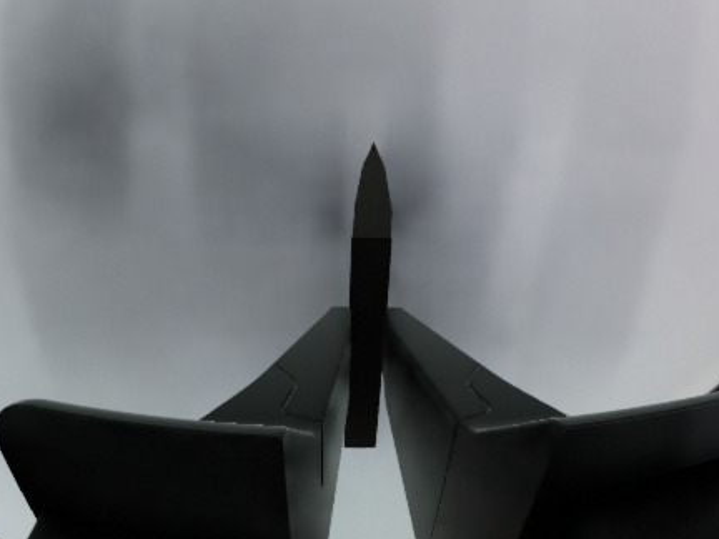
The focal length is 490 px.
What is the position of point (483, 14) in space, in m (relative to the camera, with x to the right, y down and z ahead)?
(0.032, -0.065, 0.110)

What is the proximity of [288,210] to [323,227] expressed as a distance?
11 mm

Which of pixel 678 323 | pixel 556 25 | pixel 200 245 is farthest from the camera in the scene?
pixel 678 323

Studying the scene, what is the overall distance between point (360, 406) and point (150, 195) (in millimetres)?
80

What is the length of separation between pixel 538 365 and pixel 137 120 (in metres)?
0.146

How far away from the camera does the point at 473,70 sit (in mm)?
116

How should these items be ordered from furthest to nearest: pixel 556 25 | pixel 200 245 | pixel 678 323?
pixel 678 323, pixel 200 245, pixel 556 25

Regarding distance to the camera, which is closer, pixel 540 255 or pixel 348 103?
pixel 348 103

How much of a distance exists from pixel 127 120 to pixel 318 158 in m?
0.054

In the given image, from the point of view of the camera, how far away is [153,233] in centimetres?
13.1

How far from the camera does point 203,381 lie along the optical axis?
0.152 meters

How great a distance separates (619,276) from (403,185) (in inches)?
3.13

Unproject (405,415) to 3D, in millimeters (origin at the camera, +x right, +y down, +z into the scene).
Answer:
(8, 26, 85)

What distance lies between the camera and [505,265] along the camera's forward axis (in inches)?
5.49

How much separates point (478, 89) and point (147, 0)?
0.091 metres

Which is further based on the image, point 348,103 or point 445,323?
point 445,323

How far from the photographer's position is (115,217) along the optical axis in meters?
0.128

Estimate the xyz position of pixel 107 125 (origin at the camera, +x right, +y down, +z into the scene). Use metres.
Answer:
(-0.070, -0.038, 0.117)

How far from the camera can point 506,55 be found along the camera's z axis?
4.51 inches

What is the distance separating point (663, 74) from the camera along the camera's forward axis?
0.117m

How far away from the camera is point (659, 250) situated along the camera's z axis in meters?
0.141

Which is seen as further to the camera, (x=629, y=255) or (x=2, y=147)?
(x=629, y=255)

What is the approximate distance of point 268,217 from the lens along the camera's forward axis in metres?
0.130
